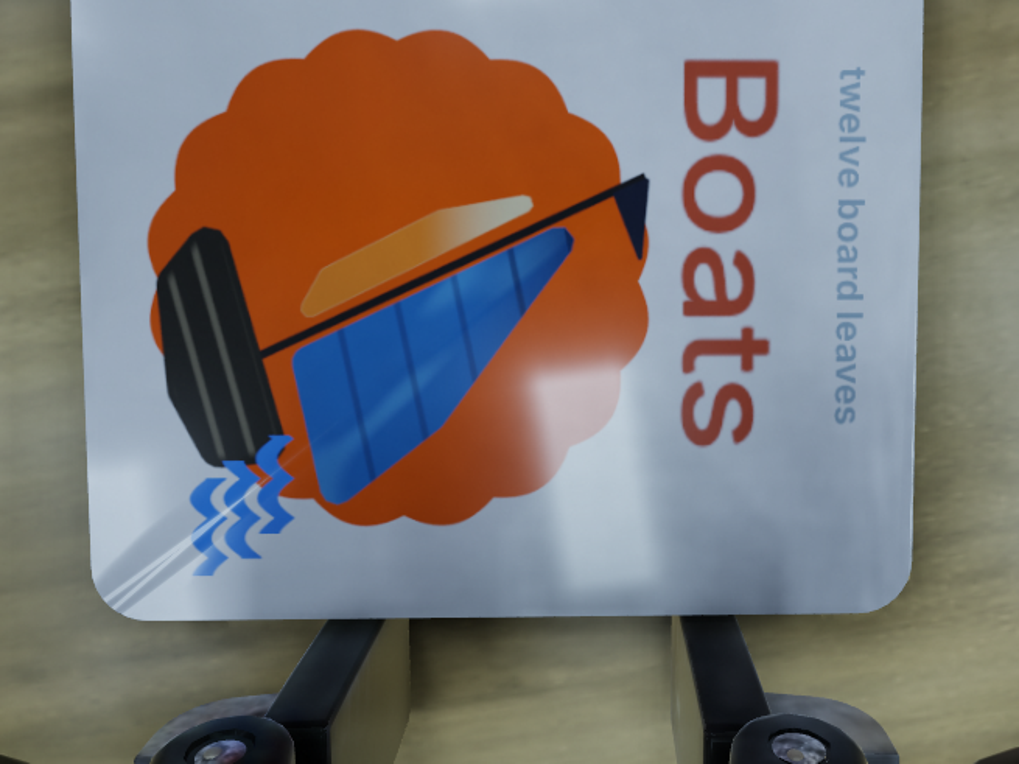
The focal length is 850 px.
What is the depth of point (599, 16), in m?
0.100
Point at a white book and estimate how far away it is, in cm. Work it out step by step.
Location: (467, 371)
Edges: (79, 244), (919, 244)
Span in pixels = 919 - 79 = 840 px
Real span ≈ 10.0 cm
Distance = focal length × real span / span in pixels = 850 × 10.0 / 840 = 10.1 cm
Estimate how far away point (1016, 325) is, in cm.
11.8
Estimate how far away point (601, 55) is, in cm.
10.0
